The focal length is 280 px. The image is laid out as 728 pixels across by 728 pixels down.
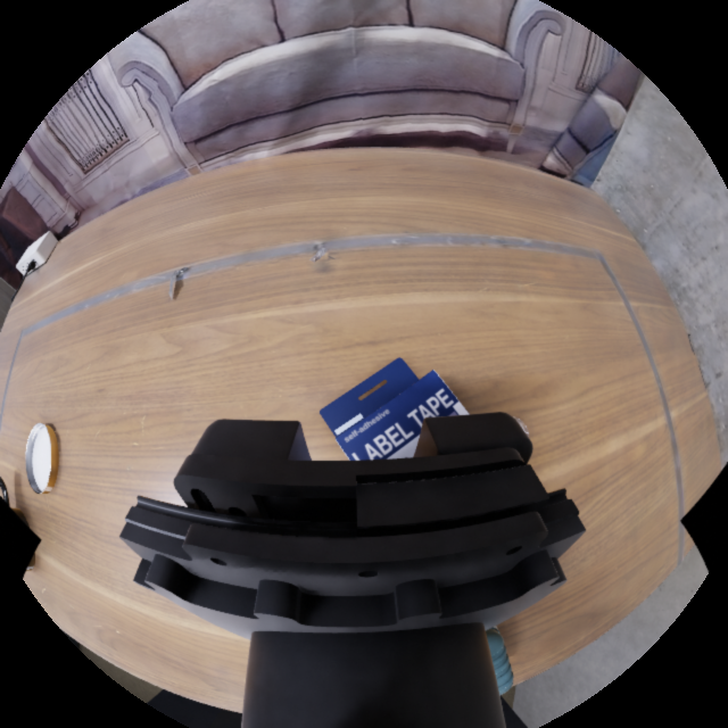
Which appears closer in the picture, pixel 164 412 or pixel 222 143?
pixel 164 412

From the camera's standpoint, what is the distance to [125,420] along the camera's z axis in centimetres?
19.3

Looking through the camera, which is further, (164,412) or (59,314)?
(59,314)

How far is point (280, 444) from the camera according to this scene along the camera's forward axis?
0.146ft

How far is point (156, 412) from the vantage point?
199 millimetres

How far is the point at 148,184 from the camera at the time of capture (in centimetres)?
34.0

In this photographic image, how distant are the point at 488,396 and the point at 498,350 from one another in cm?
4.6

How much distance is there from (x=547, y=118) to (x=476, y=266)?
16.36 inches

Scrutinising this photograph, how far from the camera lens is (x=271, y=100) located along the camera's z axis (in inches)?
10.54

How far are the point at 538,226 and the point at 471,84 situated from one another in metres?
0.283

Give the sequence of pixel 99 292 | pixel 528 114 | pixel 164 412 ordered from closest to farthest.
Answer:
1. pixel 164 412
2. pixel 99 292
3. pixel 528 114

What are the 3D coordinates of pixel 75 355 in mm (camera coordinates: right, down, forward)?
(-367, -11, 217)

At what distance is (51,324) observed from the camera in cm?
23.6

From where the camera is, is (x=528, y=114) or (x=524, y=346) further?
(x=528, y=114)

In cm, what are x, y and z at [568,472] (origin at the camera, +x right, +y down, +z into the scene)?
(18.0, 9.6, 18.5)

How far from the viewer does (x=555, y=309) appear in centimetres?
25.2

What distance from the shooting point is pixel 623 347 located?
238mm

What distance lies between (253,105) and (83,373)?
44.1 centimetres

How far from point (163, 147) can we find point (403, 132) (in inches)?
16.70

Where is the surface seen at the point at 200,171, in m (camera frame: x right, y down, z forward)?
(-0.300, -0.354, 0.362)

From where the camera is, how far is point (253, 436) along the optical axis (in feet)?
0.151

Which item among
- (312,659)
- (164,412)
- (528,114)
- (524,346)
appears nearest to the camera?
(312,659)

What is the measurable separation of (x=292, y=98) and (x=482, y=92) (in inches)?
12.30
